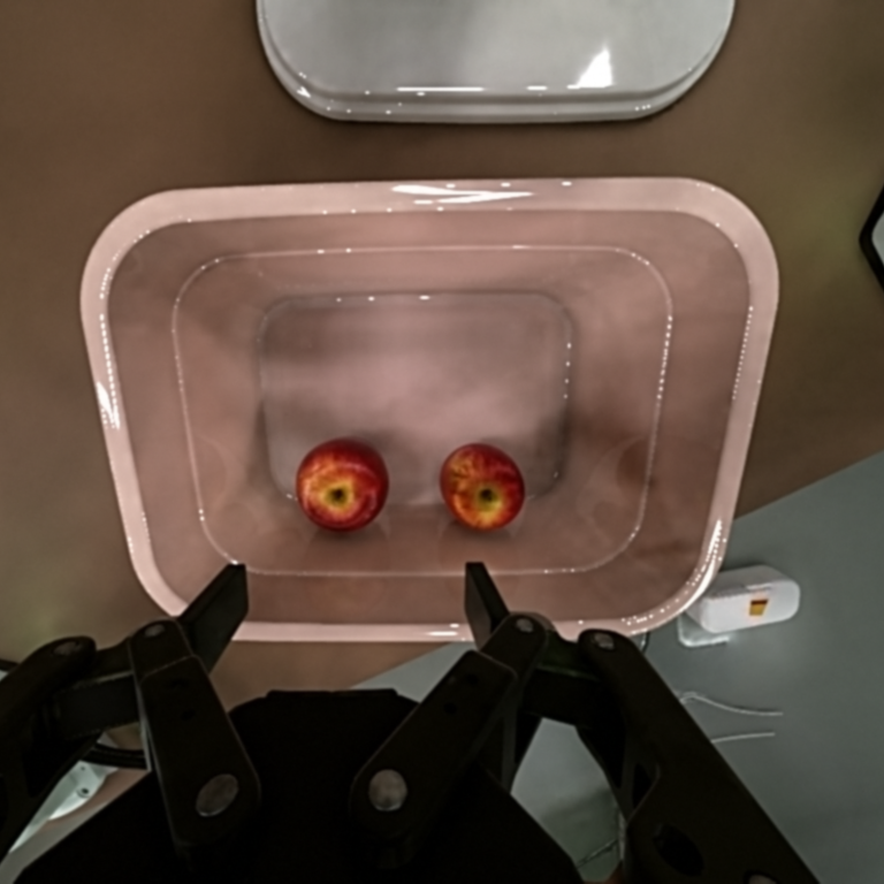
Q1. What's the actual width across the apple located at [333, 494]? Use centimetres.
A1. roughly 7.1 cm

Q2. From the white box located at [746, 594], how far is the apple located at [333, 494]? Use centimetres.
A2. roughly 140.5 cm

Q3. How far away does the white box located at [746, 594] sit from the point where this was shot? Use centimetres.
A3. roughly 107.9 cm

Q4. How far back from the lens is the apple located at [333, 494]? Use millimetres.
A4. roughly 281 mm

